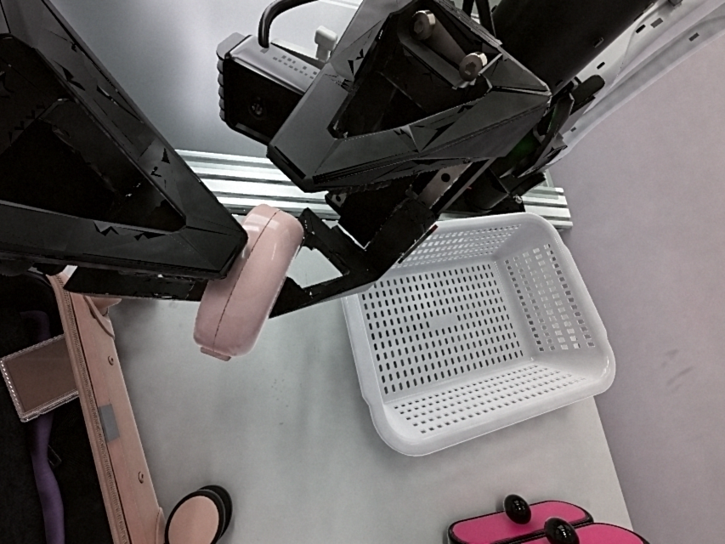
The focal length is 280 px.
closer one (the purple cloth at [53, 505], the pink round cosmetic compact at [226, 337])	The pink round cosmetic compact.
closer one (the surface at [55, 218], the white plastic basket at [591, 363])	The surface at [55, 218].
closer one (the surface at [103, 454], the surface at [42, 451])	The surface at [103, 454].
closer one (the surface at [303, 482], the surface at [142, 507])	The surface at [142, 507].
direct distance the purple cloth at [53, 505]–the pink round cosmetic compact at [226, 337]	0.39 m.
